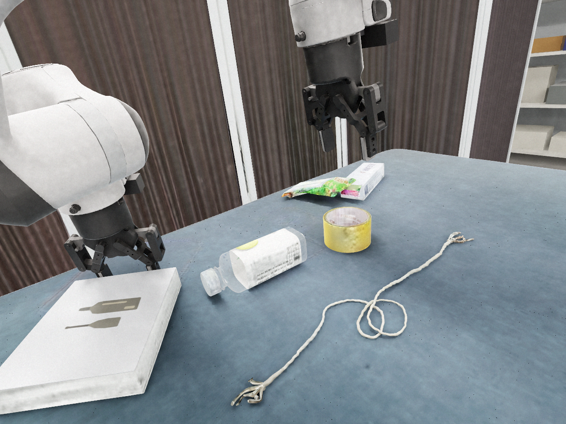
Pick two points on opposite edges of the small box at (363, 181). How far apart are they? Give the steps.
Actual span ≈ 7.4 cm
Edge pixels: (352, 172), (373, 189)
Span in the image = √((373 - 352)² + (189 - 172)²) = 27 px
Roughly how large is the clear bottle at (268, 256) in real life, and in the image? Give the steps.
Actual span ≈ 15.9 cm
Edge pixels: (218, 278), (305, 240)
Span in the image = √((305 - 218)² + (278 - 240)²) = 95 px
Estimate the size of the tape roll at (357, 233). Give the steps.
Actual span ≈ 8.7 cm
Edge pixels: (323, 229), (370, 229)
Span in the image = 370 - 323 = 47 px
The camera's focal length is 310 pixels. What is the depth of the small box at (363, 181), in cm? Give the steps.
Depth = focal length · actual span / span in the image = 310 · 7.4 / 27 = 85.0 cm
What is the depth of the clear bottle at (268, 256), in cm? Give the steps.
Depth = focal length · actual span / span in the image = 310 · 15.9 / 95 = 51.9 cm
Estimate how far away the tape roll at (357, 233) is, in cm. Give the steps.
Depth = focal length · actual span / span in the image = 310 · 8.7 / 47 = 57.4 cm
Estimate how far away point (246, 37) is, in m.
1.096
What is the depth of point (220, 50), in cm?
104.8
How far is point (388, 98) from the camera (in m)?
1.475
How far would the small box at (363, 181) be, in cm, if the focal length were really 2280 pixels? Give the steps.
Depth = focal length · actual span / span in the image = 2280 · 7.4 / 27 = 624.9 cm
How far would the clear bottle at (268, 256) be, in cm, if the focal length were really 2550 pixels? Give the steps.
Depth = focal length · actual span / span in the image = 2550 · 15.9 / 95 = 426.8 cm
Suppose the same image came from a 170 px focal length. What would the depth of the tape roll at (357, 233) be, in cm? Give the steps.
Depth = focal length · actual span / span in the image = 170 · 8.7 / 47 = 31.5 cm
